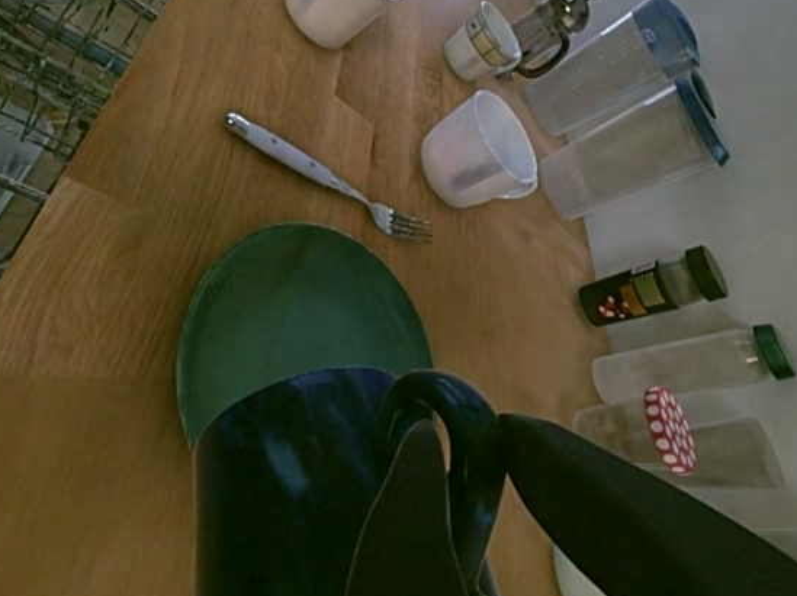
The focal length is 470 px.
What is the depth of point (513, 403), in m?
0.448
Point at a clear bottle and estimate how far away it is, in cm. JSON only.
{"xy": [661, 366], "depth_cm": 53.2}
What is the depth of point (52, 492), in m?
0.198
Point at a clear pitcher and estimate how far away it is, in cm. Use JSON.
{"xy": [614, 79], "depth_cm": 72.6}
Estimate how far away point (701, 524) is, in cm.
7.8
